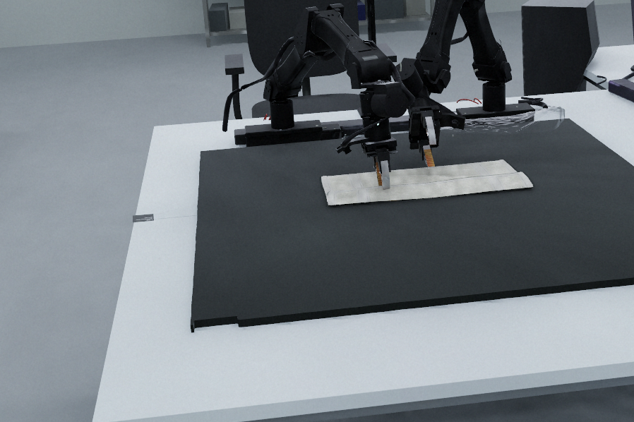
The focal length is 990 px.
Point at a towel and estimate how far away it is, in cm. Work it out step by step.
Position in the image: (464, 176)
Edge pixels: (322, 192), (525, 173)
Apparent size = √((525 − 322)² + (192 − 173)²) = 204 px
Physical size ≈ 45.0 cm
Depth = focal length × physical size ÷ apparent size = 990 × 45.0 ÷ 204 = 218.4 cm
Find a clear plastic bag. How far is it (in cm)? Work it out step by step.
Position in the image: (531, 122)
Edge pixels: (441, 130), (564, 117)
Apparent size = √((564 − 441)² + (130 − 117)²) = 124 px
Physical size ≈ 33.0 cm
Depth = focal length × physical size ÷ apparent size = 990 × 33.0 ÷ 124 = 263.5 cm
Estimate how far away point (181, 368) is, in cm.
151.5
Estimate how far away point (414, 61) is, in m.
2.263
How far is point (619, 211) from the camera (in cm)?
200.6
